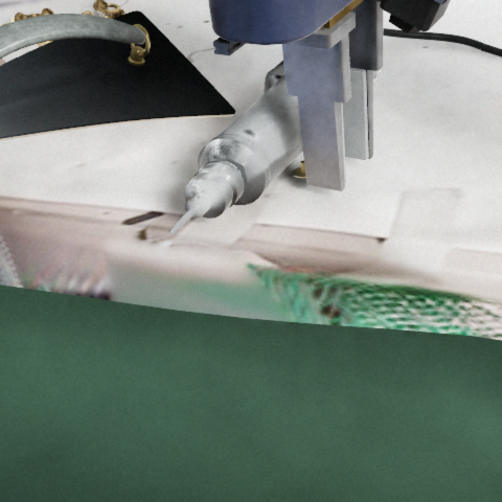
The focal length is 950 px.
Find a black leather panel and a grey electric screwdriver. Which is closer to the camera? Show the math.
Black leather panel: pixel (45, 78), depth ≈ 55.6 cm
Grey electric screwdriver: pixel (243, 167), depth ≈ 45.0 cm
Depths: 45.0 < 55.6
Closer to the camera: grey electric screwdriver
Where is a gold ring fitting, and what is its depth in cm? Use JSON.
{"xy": [137, 51], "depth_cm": 56.9}
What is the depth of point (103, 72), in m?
0.56
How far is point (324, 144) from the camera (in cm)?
44.8
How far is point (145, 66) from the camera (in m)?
0.58
